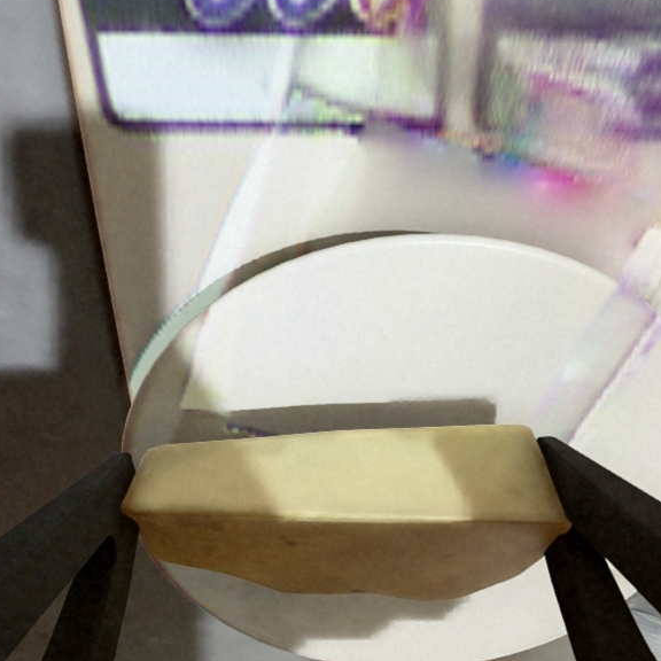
How far back from the lens is the yellow block at (286, 526)? Use inches.
Approx. 4.0 inches.
Let me know the depth of the spot at pixel (443, 480). Use inches.
Approx. 4.0 inches.
Which is more close to camera, the spot at pixel (567, 625) or the spot at pixel (41, 113)?
The spot at pixel (567, 625).
Tell me the distance from the viewpoint to the spot at pixel (533, 178). Use inches.
Approx. 4.7 inches.
How far into the scene is the spot at pixel (537, 164), counting from the camera? Use inches.
Approx. 4.7 inches.
